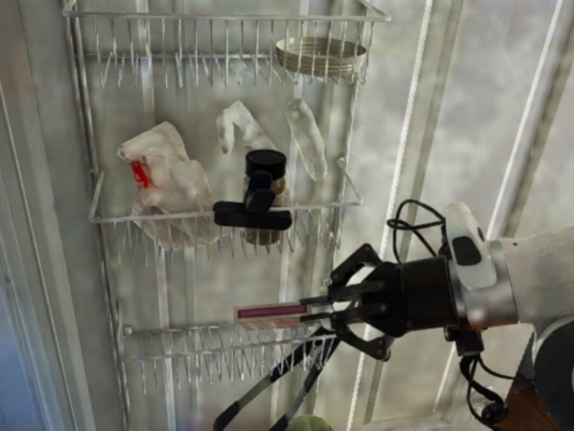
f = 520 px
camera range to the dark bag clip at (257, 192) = 0.51 m
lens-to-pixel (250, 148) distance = 0.58 m
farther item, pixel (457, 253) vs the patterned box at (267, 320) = the patterned box at (267, 320)
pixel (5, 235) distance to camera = 0.66 m
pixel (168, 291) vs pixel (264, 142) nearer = pixel (264, 142)
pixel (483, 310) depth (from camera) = 0.52 m
